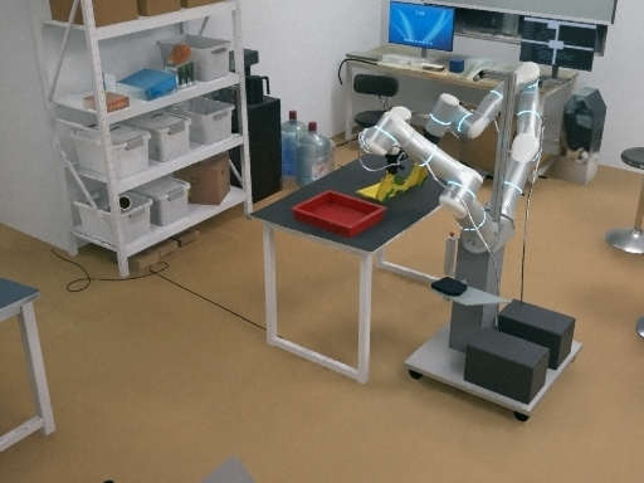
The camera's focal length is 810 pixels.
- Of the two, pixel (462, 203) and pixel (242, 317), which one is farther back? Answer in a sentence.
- Of the pair pixel (462, 203) and pixel (242, 317), the one farther out is pixel (242, 317).
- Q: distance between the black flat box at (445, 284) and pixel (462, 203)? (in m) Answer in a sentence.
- From the black flat box at (445, 284) to pixel (462, 203) it is 0.52 metres.
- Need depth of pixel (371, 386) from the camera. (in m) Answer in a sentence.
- Pixel (371, 386) sits 3.87 metres from the camera.
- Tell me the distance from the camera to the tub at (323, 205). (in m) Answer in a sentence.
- The estimated depth of the tub at (323, 205) from the camera is 3.93 metres.
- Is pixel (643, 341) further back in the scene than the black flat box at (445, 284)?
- Yes.
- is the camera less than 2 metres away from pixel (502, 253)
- No.
